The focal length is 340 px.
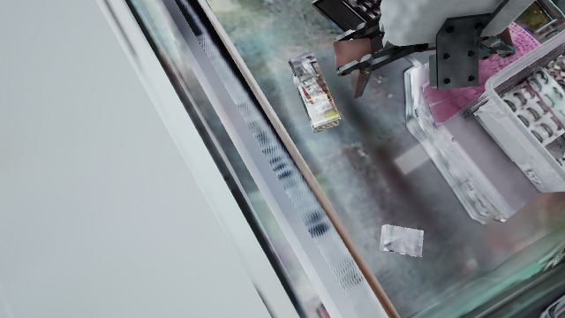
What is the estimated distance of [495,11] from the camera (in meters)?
0.202

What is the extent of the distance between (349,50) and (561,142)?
36.0cm

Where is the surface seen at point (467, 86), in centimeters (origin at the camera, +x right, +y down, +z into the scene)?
(12.4, -4.9, 22.9)

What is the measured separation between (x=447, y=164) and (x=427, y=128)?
0.055m

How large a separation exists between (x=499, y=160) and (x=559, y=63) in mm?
160

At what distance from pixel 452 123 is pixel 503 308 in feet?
0.789

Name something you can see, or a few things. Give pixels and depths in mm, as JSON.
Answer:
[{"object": "small box", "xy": [392, 239], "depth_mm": 424}, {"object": "flat clear cover", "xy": [476, 174], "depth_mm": 450}, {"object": "small rectangular medicine package", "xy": [307, 76], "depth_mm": 481}]

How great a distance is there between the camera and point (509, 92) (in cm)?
42.0

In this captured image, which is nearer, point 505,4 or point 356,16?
point 505,4

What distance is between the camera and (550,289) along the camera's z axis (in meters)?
0.421

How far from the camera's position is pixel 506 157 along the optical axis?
1.486 feet

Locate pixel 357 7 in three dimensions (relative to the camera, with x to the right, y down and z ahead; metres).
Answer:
(0.114, -0.229, 0.518)

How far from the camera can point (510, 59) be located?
0.484 meters

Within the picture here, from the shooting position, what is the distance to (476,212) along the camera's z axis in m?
0.447

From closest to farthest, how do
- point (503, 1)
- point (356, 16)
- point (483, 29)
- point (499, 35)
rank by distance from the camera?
point (503, 1) → point (483, 29) → point (499, 35) → point (356, 16)

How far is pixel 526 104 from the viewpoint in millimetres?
415

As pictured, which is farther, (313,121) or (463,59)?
(313,121)

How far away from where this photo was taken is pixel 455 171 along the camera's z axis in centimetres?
45.3
